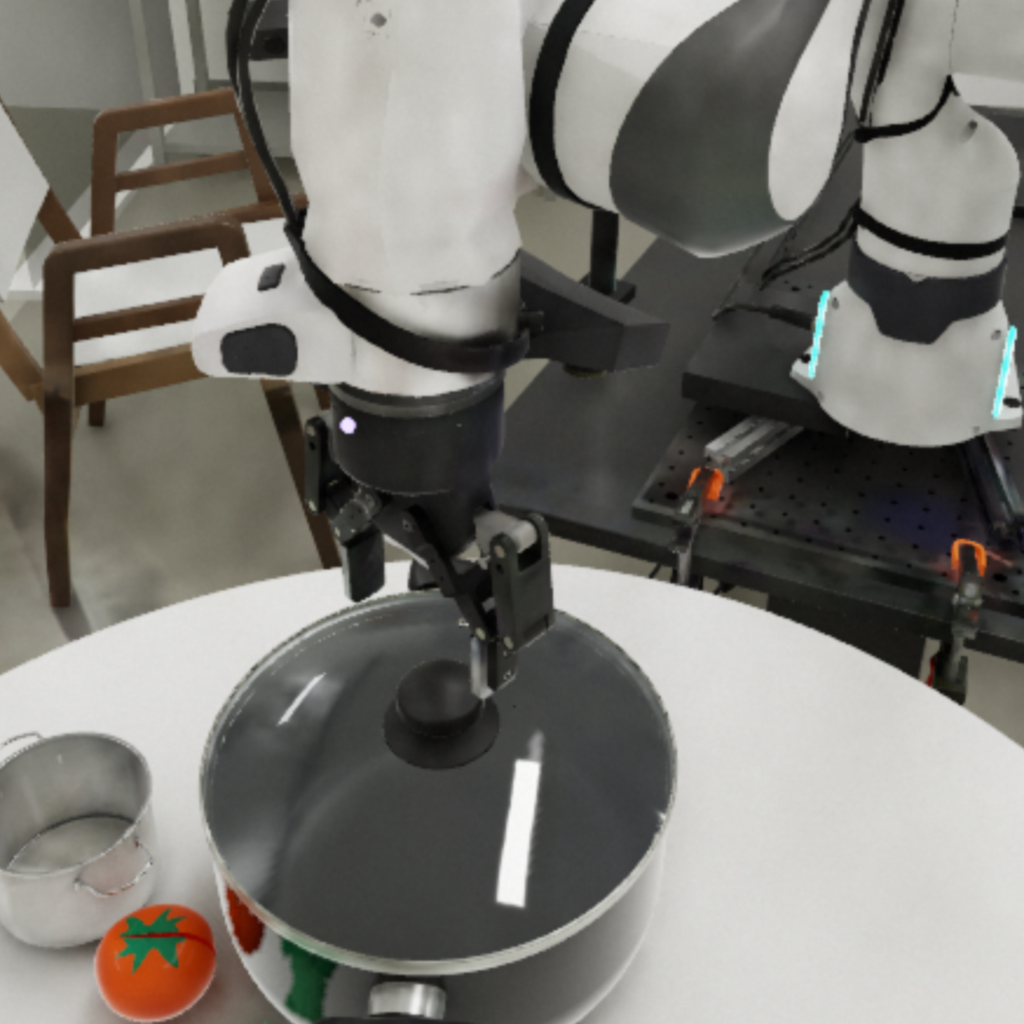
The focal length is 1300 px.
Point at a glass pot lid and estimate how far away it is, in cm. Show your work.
Location: (488, 868)
Endpoints: (199, 780), (677, 780)
Apparent span = 677 - 199 = 478 px
True span ~ 24.2 cm
Distance from the camera = focal length * true span / apparent span = 1300 * 24.2 / 478 = 65.8 cm
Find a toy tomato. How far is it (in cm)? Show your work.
Location: (146, 924)
Endpoints: (112, 927), (210, 929)
Apparent span = sqrt((210 - 112)**2 + (929 - 927)**2) = 98 px
True span ~ 5.0 cm
Distance from the camera = focal length * true span / apparent span = 1300 * 5.0 / 98 = 66.3 cm
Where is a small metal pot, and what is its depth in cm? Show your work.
Location: (78, 877)
Endpoints: (63, 733), (63, 946)
Apparent span = 946 - 733 = 213 px
True span ~ 11.2 cm
Distance from the camera = focal length * true span / apparent span = 1300 * 11.2 / 213 = 68.4 cm
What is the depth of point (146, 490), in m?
2.260
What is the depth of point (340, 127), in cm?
45.8
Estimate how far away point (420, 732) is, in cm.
64.3
